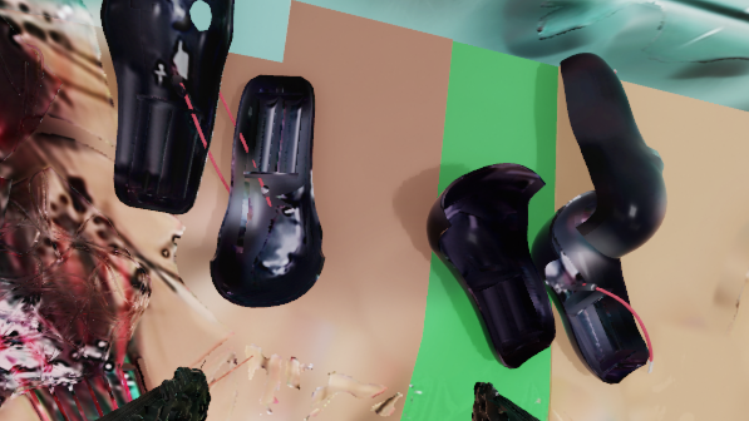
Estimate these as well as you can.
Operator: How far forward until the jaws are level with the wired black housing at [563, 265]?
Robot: 17.3 cm
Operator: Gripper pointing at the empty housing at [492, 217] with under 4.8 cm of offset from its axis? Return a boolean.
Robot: false
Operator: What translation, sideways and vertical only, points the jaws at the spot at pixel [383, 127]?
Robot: 2.7 cm to the right; 6.7 cm up
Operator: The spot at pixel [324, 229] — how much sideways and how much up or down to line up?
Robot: 1.3 cm to the left; 0.1 cm up
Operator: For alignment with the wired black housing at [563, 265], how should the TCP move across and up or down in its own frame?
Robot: 16.8 cm to the right; 3.1 cm down
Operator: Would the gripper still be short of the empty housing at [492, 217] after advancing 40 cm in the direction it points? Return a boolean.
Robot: false
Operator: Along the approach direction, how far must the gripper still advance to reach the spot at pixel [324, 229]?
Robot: 14.9 cm
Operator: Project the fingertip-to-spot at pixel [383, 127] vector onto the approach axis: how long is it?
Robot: 18.4 cm
